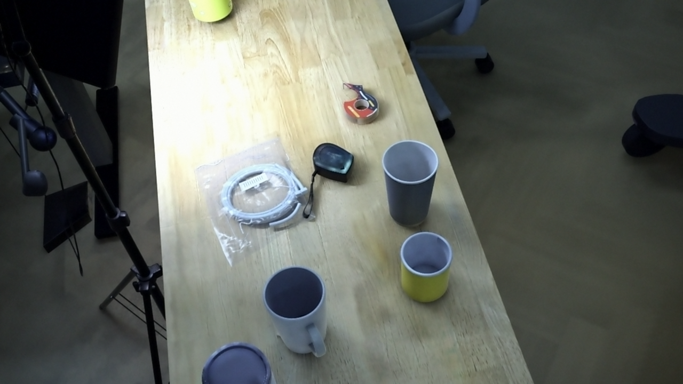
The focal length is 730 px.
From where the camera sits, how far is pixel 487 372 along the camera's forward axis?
3.406 ft

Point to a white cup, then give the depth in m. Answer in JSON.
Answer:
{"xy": [284, 295], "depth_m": 1.055}

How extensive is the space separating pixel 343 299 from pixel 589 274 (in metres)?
1.029

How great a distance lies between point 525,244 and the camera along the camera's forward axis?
198.7cm

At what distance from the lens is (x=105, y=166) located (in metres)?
2.174

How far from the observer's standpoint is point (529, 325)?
1.841 meters

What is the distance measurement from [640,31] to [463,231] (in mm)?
1632

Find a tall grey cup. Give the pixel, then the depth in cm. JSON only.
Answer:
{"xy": [411, 200], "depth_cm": 112.1}

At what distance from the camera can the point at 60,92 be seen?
1925 millimetres

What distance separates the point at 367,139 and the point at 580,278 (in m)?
0.892

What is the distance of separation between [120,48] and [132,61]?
0.086m

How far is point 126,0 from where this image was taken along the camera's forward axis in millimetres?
2747

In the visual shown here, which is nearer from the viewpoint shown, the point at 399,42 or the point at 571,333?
the point at 399,42

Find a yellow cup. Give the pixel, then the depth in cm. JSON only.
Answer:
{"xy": [431, 284], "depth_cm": 106.4}

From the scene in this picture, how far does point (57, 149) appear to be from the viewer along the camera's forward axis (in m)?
2.309

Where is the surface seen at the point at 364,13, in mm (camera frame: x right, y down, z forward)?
(48, -376, 1531)

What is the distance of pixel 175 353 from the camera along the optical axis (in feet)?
3.567

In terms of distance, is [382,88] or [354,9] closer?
[382,88]

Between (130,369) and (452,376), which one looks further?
(130,369)

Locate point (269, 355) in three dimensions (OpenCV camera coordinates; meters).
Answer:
(-0.106, 0.242, 1.075)
